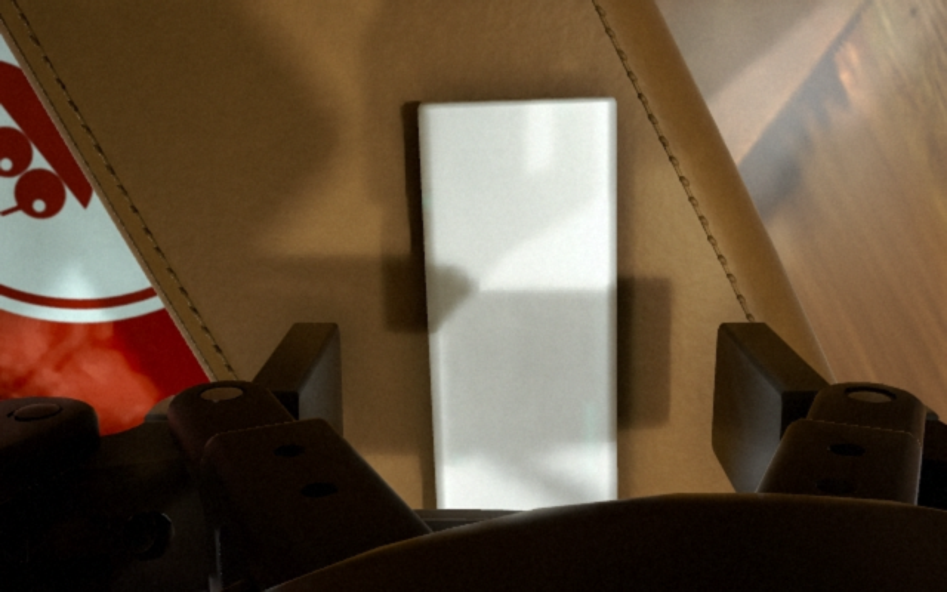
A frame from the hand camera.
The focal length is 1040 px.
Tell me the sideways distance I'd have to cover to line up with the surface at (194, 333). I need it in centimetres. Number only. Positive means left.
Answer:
5.9
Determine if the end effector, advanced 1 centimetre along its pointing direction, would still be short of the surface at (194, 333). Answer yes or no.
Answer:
Yes.
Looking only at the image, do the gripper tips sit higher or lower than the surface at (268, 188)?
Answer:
Lower.
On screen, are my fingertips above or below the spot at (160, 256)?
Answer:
Below.
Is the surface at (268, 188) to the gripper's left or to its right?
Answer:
left
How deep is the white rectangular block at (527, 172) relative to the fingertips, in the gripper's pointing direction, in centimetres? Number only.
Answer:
0.9
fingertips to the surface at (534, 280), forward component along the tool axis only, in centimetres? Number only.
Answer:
0.9
